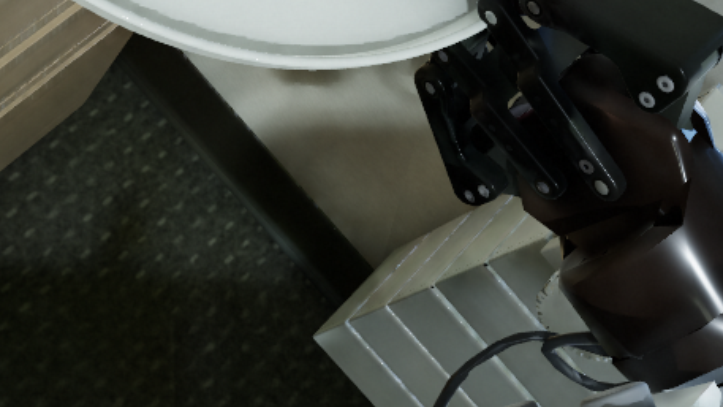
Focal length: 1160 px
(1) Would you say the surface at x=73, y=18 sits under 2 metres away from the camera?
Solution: Yes
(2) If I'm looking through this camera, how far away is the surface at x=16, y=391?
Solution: 1.066 metres
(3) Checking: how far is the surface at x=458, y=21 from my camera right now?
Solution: 0.380 metres
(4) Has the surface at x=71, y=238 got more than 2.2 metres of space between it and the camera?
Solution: No
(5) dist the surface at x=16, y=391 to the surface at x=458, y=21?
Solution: 0.806 metres
